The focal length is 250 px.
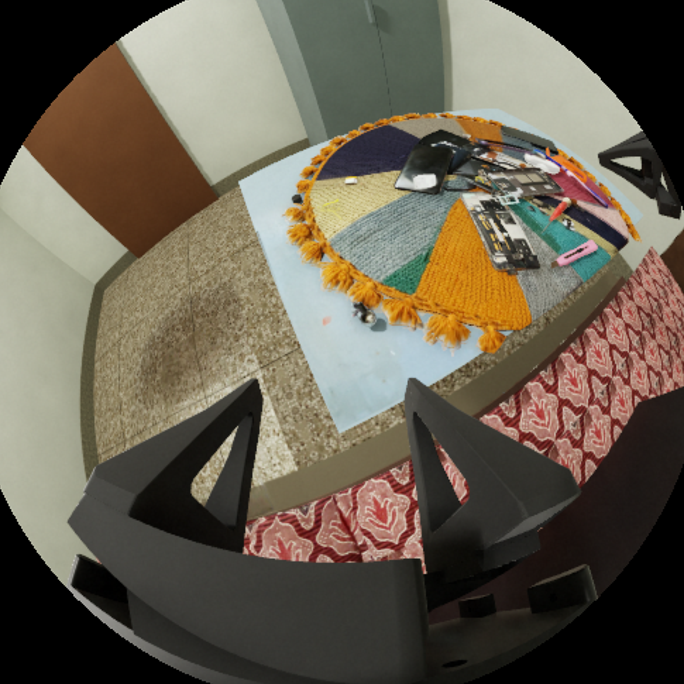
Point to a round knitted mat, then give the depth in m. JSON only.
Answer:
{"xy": [419, 254], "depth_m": 0.274}

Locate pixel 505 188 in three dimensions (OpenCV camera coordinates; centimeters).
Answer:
(25.5, -23.6, 28.6)

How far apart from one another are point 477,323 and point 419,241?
12.1 cm

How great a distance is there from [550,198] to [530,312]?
0.833ft

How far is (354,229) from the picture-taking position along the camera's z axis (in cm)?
30.7

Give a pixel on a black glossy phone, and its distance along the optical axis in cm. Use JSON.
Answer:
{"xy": [425, 179], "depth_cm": 31.1}

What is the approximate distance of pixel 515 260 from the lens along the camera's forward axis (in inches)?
9.41

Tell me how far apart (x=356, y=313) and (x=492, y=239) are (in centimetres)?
20.0

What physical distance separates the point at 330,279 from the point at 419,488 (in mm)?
236

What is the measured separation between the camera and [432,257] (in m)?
0.270

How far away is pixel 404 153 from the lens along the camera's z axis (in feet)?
1.192

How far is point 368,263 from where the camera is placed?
28.3 centimetres

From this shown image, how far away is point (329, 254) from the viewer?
30.2 centimetres

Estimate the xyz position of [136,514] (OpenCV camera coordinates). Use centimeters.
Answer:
(-3.8, 3.3, 2.9)

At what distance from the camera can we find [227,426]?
73 mm

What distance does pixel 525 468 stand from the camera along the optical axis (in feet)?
0.130

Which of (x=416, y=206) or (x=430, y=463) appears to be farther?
(x=416, y=206)

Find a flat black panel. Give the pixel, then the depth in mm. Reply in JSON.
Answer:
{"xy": [459, 143], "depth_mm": 350}

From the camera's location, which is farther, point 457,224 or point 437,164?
point 437,164

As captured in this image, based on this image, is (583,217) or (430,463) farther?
(583,217)
